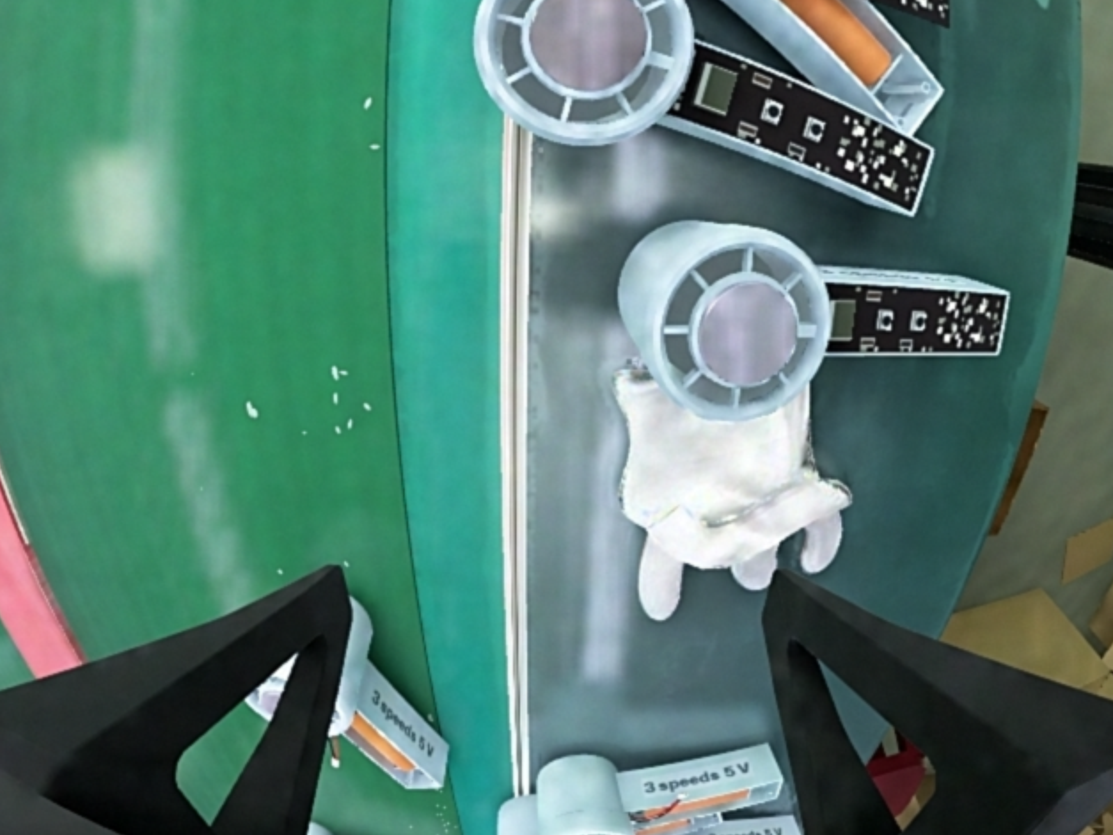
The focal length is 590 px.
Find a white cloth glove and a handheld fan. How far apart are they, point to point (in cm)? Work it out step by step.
White cloth glove: at (719, 477), depth ≈ 22.8 cm
Handheld fan: at (579, 803), depth ≈ 28.0 cm
Offset across the image ≈ 21.0 cm
Depth offset = 28.0 - 22.8 = 5.2 cm
Total distance = sqrt(offset across the image^2 + depth offset^2) = sqrt(21.0^2 + 5.2^2) = 21.6 cm
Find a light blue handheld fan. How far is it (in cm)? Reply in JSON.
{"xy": [751, 295], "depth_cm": 15.2}
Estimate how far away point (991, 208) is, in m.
0.20
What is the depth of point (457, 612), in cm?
27.4
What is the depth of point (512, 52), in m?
0.15
